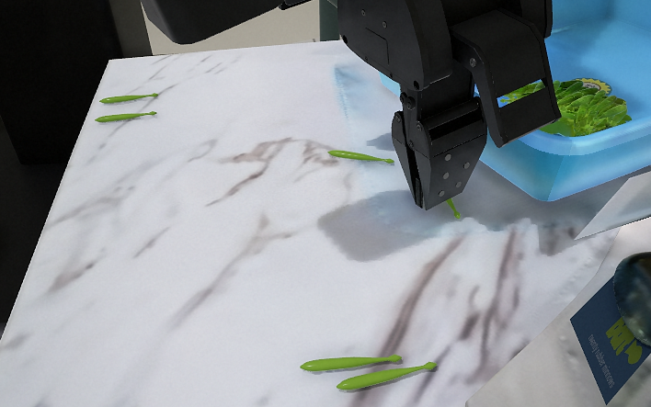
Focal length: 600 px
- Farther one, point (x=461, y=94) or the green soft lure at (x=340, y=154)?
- the green soft lure at (x=340, y=154)
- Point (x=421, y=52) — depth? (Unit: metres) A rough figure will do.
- 0.25 meters
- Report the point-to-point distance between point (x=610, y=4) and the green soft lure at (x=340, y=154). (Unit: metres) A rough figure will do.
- 0.35 meters
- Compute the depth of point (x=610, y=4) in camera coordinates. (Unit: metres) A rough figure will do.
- 0.57 meters
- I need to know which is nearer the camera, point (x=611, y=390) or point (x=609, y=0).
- point (x=611, y=390)
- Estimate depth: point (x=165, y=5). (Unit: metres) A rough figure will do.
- 0.21 meters
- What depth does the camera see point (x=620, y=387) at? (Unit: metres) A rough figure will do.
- 0.24 meters
